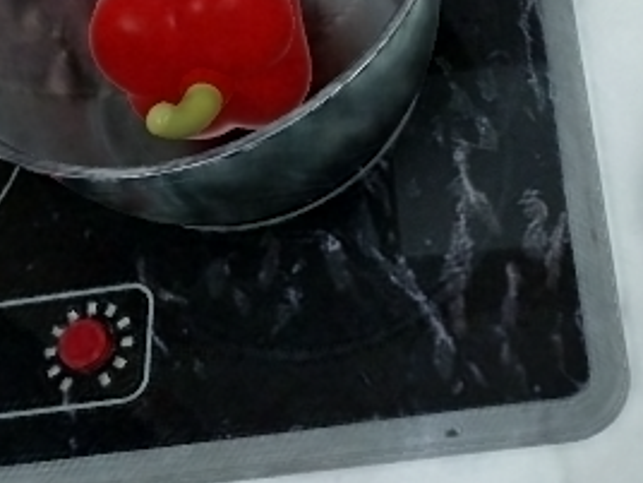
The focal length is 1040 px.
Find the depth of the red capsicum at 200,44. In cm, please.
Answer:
The camera is 22.5 centimeters from the red capsicum at 200,44.
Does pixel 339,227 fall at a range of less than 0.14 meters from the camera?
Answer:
No.
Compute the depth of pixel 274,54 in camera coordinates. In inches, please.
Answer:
9.1 inches from the camera.
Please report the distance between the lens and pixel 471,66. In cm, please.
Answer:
Somewhere near 25.0 centimeters.
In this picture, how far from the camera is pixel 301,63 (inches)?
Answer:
Roughly 9.4 inches.
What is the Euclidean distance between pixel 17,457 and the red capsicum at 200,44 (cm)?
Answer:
Best guess: 10.0 centimeters.
